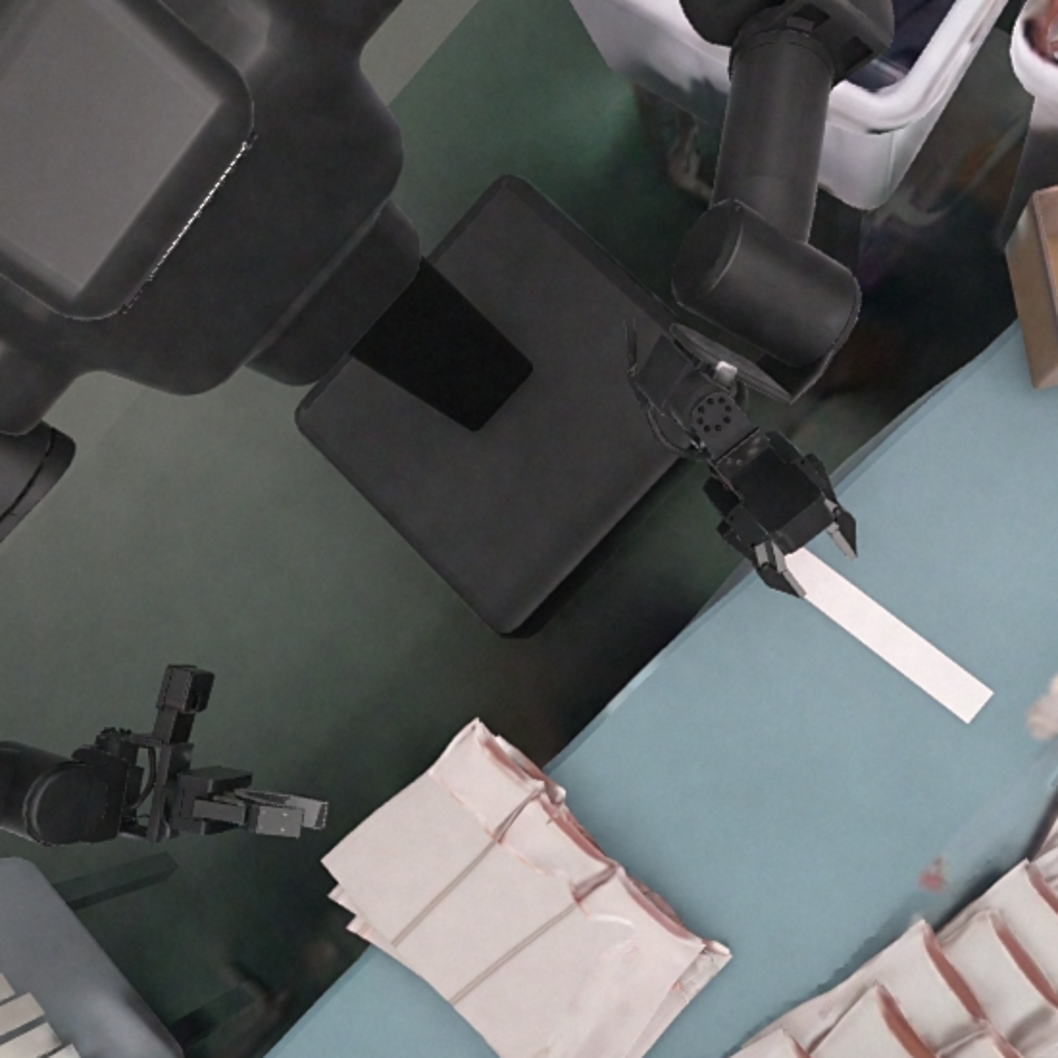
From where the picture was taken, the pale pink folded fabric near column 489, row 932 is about 37 in away.
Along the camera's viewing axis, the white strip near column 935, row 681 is 36 in out.
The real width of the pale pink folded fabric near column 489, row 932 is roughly 8 in.
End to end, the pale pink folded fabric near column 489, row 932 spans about 12 in.
